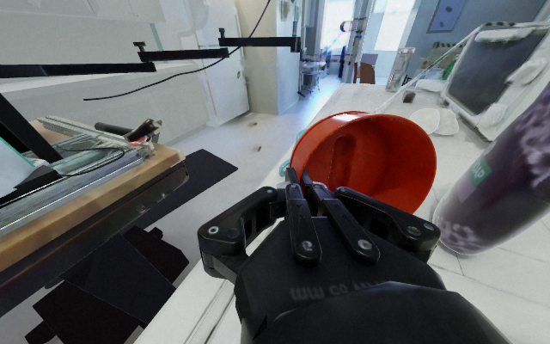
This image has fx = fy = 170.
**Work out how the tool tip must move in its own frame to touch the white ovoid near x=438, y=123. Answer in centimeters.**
right by 35.8, up by 1.7, forward by 21.5

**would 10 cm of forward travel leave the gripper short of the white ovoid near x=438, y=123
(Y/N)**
Y

